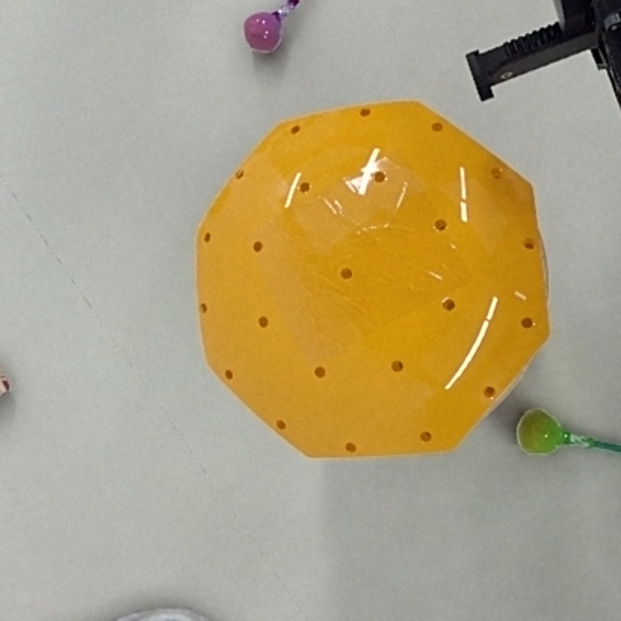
In this image, the depth of the purple lollipop at pixel (x=256, y=35) is roughly 52.6 cm.
The distance from the camera to the spot at pixel (x=138, y=523) is 56.2 cm.
The 3D distance between the purple lollipop at pixel (x=256, y=35) and the green lollipop at pixel (x=535, y=423) comes to 30.3 cm.
The picture puts the green lollipop at pixel (x=535, y=423) at a depth of 47.0 cm.
Seen from the camera, the spot at pixel (x=111, y=127) lies at a depth of 57.9 cm.
